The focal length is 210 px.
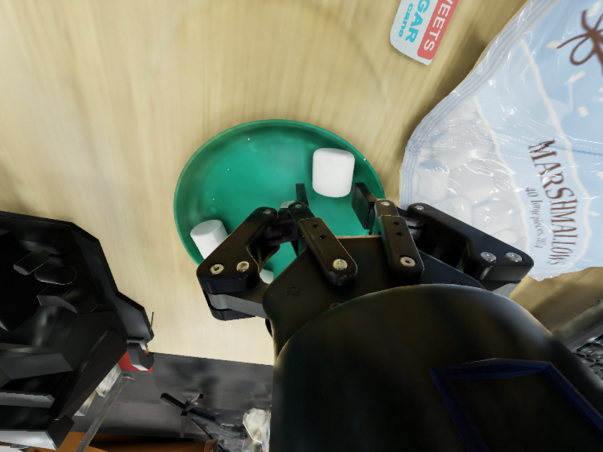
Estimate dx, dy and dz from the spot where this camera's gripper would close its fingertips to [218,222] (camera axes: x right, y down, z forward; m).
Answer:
(-0.098, 0.024, 0.018)

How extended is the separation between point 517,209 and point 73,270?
14.59 inches

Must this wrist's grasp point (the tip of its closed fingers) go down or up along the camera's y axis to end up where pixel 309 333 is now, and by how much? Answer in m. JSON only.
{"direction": "down", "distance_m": 0.051}

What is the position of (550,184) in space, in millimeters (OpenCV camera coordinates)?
(144, -24, 120)

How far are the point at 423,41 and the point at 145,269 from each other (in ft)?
1.053

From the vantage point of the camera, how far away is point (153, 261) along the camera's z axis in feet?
0.755

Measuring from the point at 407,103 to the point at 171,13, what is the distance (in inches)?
6.40

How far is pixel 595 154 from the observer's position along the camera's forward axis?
0.103m

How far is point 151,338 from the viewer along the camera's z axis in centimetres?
30.0

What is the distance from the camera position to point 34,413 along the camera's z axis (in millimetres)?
198

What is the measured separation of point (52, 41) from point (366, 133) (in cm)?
21.5

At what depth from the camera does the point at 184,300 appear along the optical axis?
10.46 inches

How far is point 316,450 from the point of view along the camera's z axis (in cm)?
3.2

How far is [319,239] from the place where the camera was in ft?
0.295

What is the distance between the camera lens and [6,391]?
0.647 ft

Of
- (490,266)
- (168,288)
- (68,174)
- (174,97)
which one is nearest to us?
(490,266)

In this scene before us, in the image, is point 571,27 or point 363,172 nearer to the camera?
point 571,27

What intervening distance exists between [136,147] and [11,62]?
80 millimetres

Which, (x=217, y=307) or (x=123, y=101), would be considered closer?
(x=217, y=307)

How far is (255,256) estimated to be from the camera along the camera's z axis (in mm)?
109

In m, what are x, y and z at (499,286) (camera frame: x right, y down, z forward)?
(0.080, 0.025, 0.084)

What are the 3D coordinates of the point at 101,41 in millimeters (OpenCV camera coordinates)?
(-127, -117, 132)

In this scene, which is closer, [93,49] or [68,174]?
[93,49]

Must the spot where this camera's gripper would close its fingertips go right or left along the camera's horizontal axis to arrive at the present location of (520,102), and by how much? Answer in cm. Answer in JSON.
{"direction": "right", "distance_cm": 9.8}

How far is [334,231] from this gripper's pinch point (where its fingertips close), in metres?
0.050

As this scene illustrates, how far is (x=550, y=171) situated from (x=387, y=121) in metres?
0.098

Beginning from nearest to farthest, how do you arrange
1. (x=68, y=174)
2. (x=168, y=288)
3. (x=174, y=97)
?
(x=174, y=97) → (x=68, y=174) → (x=168, y=288)
